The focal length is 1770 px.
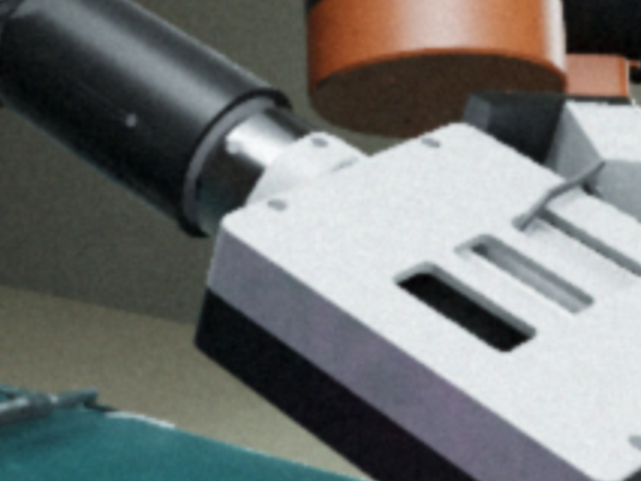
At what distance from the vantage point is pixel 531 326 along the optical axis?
0.418 m

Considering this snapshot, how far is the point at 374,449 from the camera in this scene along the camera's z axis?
1.356 feet

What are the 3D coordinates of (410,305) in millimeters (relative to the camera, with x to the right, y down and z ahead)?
(20, 15, 414)

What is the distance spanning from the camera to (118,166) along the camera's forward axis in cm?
48.5

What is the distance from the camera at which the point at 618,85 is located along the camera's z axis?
0.869 metres

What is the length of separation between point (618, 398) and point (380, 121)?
0.497m

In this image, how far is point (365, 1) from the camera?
0.818 metres

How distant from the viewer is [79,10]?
497 millimetres

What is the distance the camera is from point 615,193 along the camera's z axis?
48.5 cm

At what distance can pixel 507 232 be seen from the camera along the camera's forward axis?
0.451 m

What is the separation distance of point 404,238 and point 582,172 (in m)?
0.073

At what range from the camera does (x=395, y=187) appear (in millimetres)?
458

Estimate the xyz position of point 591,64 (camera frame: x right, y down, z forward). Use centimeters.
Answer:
(12.8, -8.4, 86.8)

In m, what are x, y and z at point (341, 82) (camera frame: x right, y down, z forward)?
(0.010, -0.074, 0.833)
